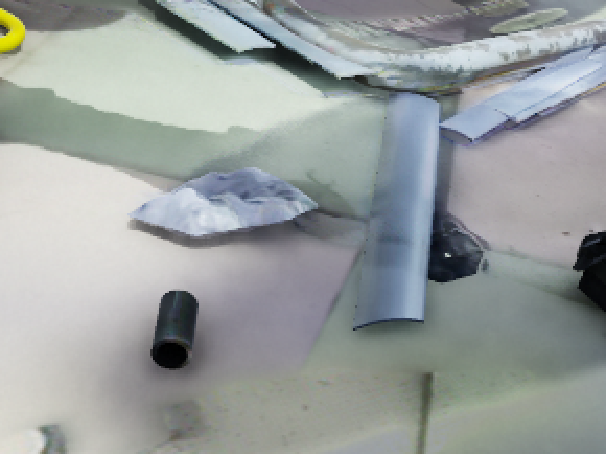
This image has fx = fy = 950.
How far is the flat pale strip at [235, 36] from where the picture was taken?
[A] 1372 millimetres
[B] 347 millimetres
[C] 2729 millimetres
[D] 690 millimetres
D
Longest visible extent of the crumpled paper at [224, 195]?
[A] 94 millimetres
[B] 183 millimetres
A
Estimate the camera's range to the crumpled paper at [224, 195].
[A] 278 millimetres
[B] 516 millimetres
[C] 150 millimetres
B
